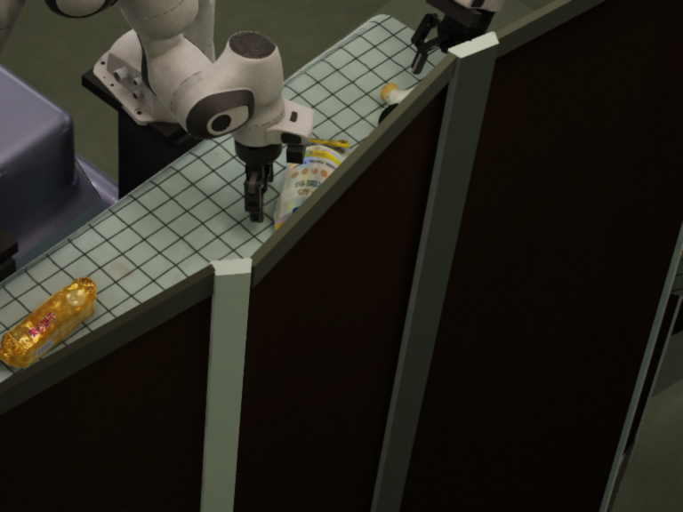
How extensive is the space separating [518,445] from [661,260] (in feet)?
1.142

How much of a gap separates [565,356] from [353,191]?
2.761ft

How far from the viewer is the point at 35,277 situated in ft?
10.513

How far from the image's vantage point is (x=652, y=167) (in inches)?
102.87

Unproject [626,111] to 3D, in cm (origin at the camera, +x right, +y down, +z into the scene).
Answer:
(34.0, -17.3, 247.0)

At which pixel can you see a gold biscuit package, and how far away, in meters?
(20, 348), 3.058 meters

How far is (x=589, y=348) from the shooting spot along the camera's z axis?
286.8 cm

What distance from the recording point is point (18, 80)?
3.451 m

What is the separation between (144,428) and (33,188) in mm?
1491

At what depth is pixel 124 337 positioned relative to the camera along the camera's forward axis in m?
1.863

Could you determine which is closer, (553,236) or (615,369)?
(553,236)

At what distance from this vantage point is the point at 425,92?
208.3cm

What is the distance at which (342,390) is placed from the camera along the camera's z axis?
2363mm

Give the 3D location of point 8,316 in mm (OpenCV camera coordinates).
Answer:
(-507, 93, 3150)

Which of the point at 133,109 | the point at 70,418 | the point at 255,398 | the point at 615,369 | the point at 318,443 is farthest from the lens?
the point at 133,109

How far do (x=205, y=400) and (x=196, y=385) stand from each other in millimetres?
33

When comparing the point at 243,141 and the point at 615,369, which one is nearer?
the point at 615,369

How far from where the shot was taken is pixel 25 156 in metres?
3.357
